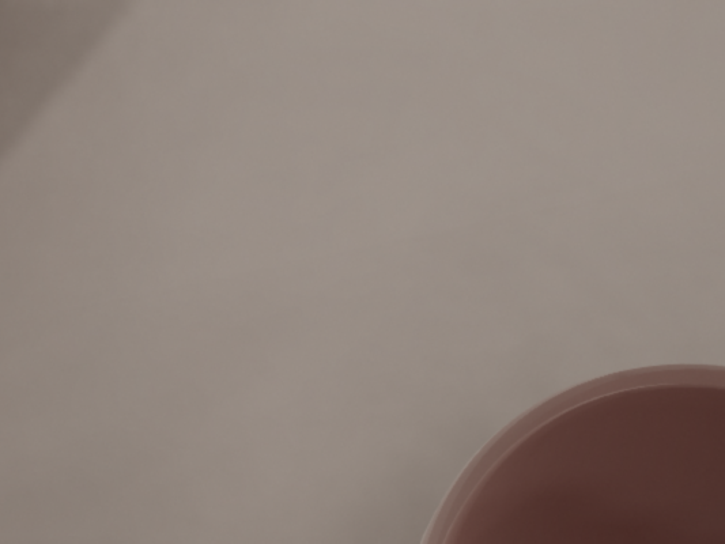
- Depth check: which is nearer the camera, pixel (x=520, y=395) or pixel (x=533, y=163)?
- Pixel (x=520, y=395).
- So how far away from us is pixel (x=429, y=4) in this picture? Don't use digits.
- Twelve inches.
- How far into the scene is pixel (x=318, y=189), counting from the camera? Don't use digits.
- Ten inches.
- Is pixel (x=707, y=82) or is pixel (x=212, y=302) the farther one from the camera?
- Pixel (x=707, y=82).
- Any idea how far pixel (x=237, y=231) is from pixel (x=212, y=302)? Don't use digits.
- One inch.
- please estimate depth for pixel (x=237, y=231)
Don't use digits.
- Ten inches.
